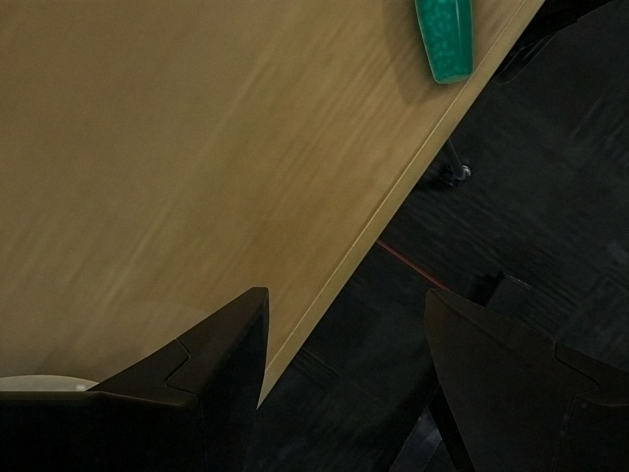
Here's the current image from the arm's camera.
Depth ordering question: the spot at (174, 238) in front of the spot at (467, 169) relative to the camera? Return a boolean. True
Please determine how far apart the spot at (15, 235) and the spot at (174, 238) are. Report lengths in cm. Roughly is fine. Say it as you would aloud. Eight centimetres.
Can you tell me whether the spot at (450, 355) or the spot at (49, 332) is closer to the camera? The spot at (450, 355).
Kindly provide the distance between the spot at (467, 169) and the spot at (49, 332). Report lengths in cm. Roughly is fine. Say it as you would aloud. Eighty-seven centimetres.
